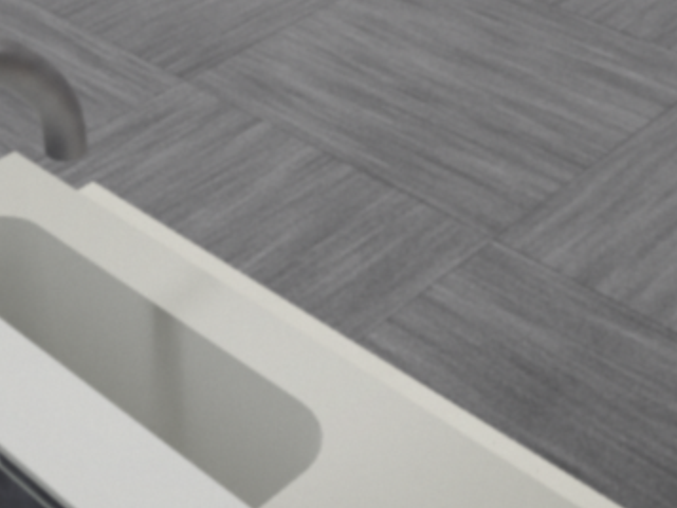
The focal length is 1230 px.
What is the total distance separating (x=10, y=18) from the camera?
1798 mm

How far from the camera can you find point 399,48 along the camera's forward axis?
5.726 feet

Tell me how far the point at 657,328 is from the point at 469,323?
0.191 metres

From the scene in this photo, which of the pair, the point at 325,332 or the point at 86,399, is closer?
the point at 86,399

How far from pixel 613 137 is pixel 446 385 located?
50.2cm

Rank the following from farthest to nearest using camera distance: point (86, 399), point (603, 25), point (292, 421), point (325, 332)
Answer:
point (603, 25) > point (325, 332) > point (292, 421) > point (86, 399)

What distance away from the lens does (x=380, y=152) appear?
60.85 inches

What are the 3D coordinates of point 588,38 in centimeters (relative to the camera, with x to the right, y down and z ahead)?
(34.3, -29.5, 177.3)

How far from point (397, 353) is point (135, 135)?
0.505 metres

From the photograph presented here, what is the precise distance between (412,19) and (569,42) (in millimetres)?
222

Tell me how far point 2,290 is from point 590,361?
0.892m

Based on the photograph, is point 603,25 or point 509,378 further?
point 603,25

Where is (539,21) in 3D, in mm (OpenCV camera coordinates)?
(281, -327, 1809)

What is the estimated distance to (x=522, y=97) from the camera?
1.651 metres

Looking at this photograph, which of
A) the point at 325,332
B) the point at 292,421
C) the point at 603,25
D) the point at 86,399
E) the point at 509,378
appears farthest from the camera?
the point at 603,25

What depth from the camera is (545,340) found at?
1.287m

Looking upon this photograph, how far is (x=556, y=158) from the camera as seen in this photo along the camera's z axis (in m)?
1.544

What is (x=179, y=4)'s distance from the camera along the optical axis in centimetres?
183.6

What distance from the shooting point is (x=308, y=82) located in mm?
1671

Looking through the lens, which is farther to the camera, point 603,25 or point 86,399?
point 603,25

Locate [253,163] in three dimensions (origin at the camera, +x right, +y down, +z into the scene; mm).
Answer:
(-105, -110, 1521)

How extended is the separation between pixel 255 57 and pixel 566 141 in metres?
0.442

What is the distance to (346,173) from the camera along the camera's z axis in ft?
4.952
